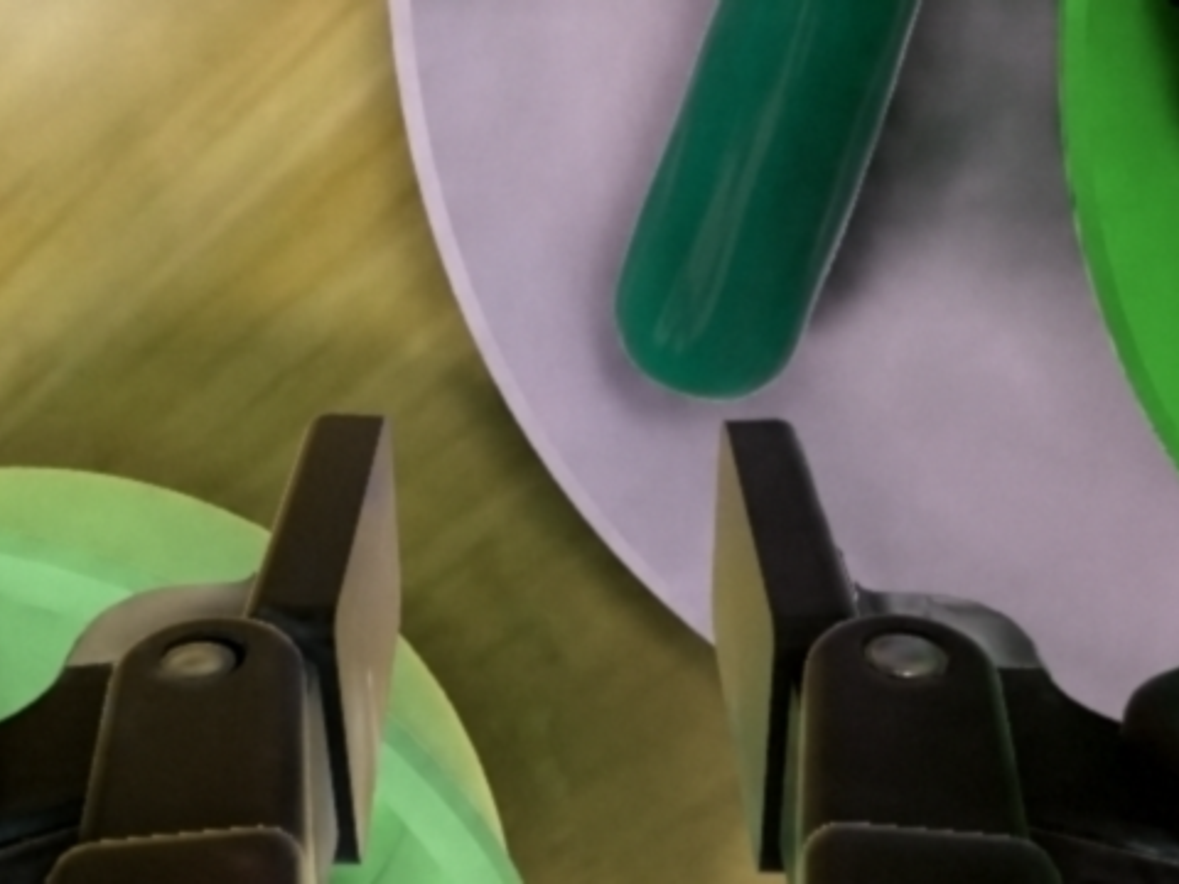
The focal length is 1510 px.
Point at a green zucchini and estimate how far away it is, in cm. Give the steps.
Pixel: (819, 72)
Edges: (663, 148), (849, 215)
Size in pixels = sqrt((849 - 663)**2 + (215 - 148)**2) = 198 px
Actual size ~ 2.3 cm
Depth = focal length * actual size / size in pixels = 1510 * 2.3 / 198 = 17.5 cm
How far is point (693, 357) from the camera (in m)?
0.182
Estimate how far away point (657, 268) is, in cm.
18.1
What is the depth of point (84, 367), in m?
0.225
